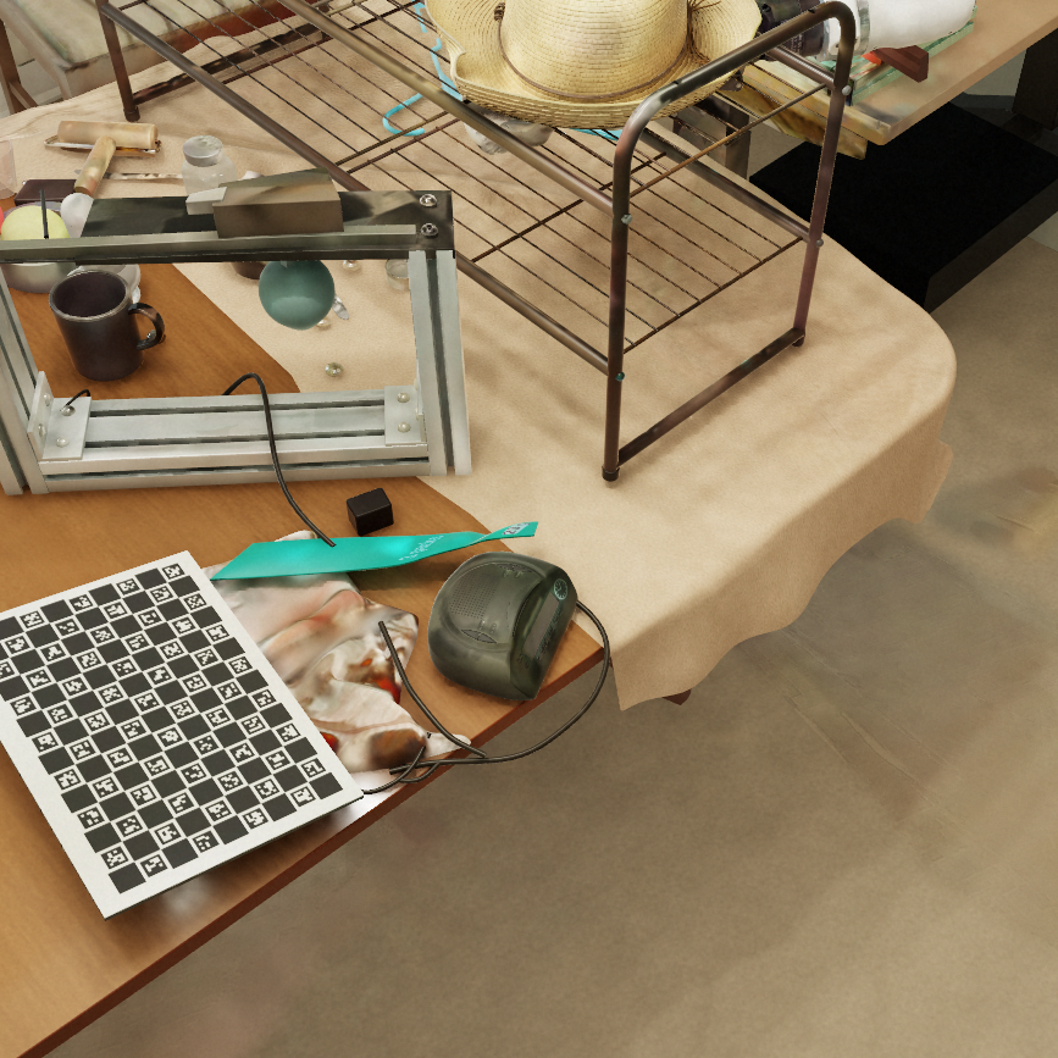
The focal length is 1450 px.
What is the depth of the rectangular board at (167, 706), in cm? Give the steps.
Actual size ≈ 20.7 cm
Edge pixels: (27, 789), (261, 652)
Size in the image = √((261 - 27)² + (789 - 652)²) = 271 px
Depth = focal length · actual size / size in the image = 1450 · 20.7 / 271 = 110.8 cm
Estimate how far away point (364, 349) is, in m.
1.496
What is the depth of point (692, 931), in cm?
192.1
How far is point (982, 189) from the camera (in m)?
2.643
